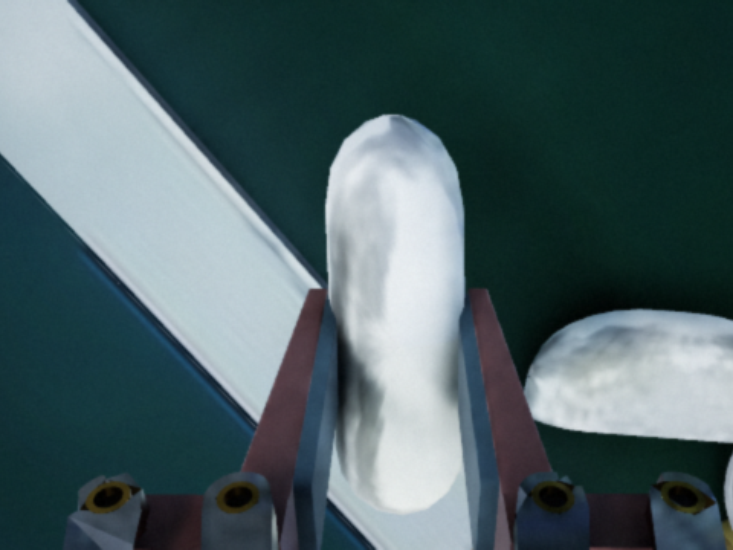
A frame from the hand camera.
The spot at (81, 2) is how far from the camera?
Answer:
roughly 23.4 centimetres
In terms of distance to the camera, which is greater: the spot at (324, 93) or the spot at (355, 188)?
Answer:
the spot at (324, 93)
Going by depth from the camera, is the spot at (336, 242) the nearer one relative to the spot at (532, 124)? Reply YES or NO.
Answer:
YES
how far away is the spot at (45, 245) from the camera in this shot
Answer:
roughly 24.5 centimetres
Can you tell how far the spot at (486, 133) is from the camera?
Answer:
roughly 23.8 centimetres
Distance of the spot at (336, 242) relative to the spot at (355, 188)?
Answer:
roughly 1.2 centimetres
